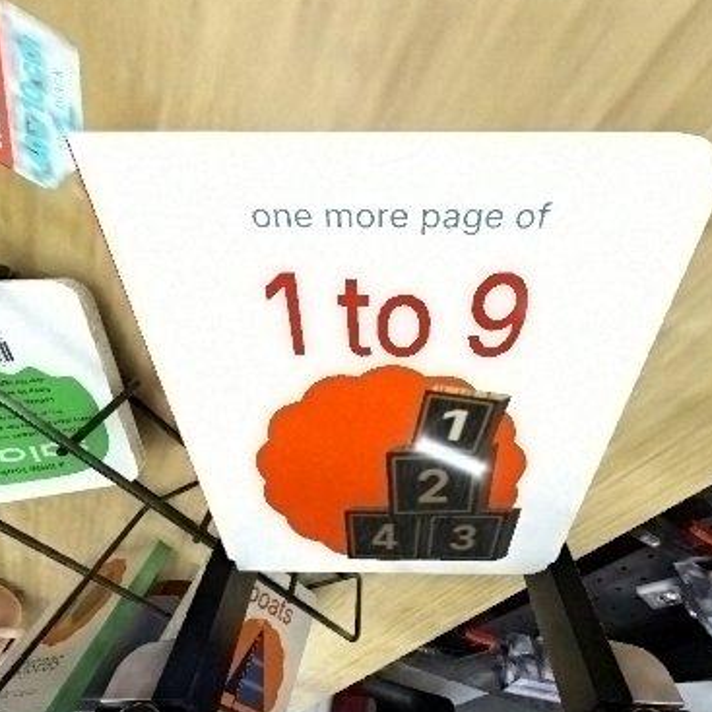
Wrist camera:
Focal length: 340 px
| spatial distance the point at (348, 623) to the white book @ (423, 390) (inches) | 13.4 |
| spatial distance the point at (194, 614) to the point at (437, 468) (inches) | 2.7 |
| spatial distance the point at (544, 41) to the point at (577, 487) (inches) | 4.9 |
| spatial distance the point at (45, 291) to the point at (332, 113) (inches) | 5.2 |
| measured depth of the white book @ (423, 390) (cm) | 6.3 |
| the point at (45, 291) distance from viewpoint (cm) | 15.4 |
